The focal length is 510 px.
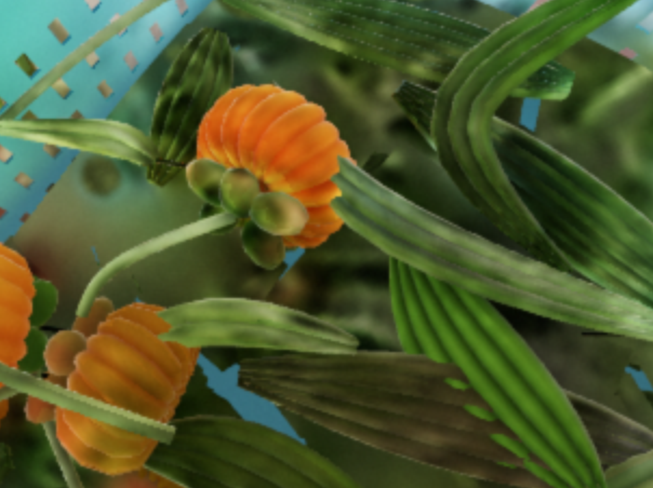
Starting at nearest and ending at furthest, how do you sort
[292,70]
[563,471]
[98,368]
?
[98,368] → [563,471] → [292,70]

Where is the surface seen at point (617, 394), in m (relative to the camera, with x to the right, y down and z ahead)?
(0.058, 0.031, 0.121)

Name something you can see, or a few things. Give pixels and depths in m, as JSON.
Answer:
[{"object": "leaf", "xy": [368, 35], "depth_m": 0.117}]

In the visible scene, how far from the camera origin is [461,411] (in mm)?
98

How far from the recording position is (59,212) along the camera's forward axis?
0.11 metres

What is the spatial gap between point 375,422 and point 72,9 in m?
0.10

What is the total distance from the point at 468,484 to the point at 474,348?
0.03 m

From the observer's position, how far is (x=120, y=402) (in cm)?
7.7

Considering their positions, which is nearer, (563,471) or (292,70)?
(563,471)

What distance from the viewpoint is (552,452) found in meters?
0.10

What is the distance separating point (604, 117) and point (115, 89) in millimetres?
114

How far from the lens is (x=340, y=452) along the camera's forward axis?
0.11 m

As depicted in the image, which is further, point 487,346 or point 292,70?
point 292,70

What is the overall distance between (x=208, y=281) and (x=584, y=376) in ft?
0.26

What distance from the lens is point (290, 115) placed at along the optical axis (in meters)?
0.09

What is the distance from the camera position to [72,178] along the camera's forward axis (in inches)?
4.34

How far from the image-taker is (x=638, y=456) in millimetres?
101

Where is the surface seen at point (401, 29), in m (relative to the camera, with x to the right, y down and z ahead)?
(0.015, -0.049, 0.119)
